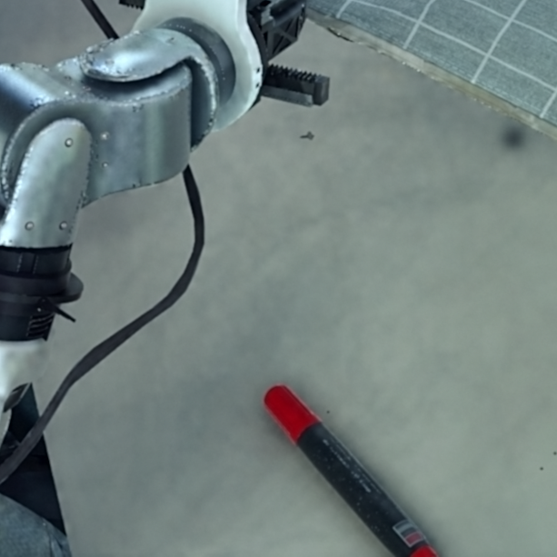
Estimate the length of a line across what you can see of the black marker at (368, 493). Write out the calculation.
Actual size ≈ 1.8 cm
Opposite edges: (351, 509), (379, 485)
Apparent size = √((379 - 351)² + (509 - 485)²) = 37 px
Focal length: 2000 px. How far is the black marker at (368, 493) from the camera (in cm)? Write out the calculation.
Distance = focal length × actual size / apparent size = 2000 × 1.8 / 37 = 97.3 cm
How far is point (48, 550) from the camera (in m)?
1.25
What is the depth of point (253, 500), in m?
1.01
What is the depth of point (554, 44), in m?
1.06
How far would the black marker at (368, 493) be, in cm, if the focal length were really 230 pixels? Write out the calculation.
Distance = focal length × actual size / apparent size = 230 × 1.8 / 37 = 11.2 cm
